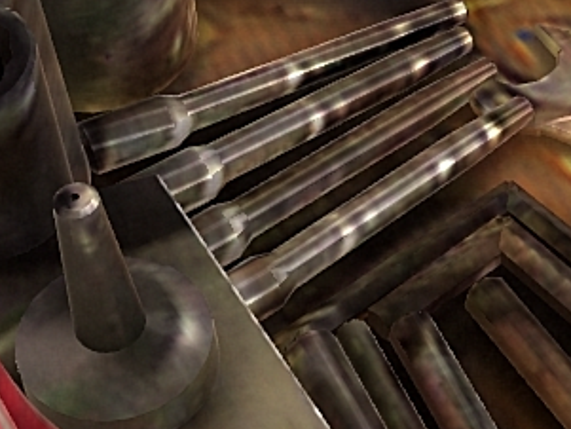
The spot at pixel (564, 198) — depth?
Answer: about 31.8 cm
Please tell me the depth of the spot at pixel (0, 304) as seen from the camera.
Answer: about 25.6 cm
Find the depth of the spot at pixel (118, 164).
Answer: about 32.4 cm
